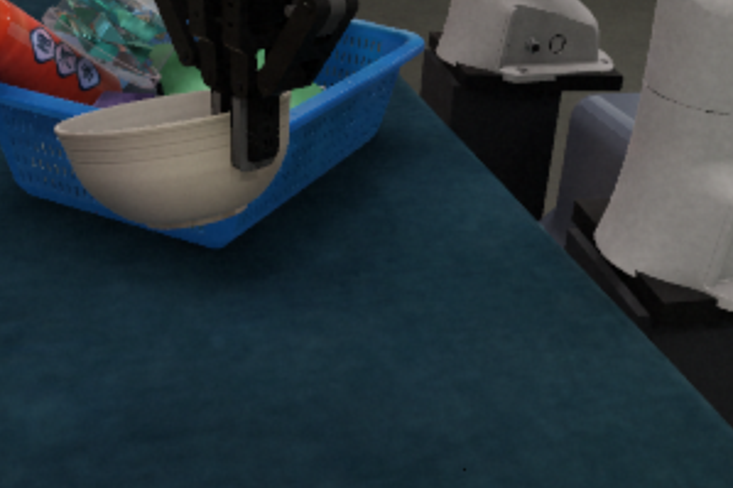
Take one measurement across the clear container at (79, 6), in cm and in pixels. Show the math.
Real size ≈ 5.0 cm
Edges: (92, 61), (129, 7)
Size in pixels = √((129 − 92)² + (61 − 7)²) = 65 px
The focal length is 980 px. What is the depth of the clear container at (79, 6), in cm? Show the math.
Distance from the camera = focal length × real size ÷ size in pixels = 980 × 5.0 ÷ 65 = 75.4 cm
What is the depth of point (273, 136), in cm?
46.9
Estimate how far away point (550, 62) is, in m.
1.200
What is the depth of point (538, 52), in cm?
118.6
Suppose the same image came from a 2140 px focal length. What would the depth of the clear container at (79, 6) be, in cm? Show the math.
Distance from the camera = focal length × real size ÷ size in pixels = 2140 × 5.0 ÷ 65 = 164.6 cm
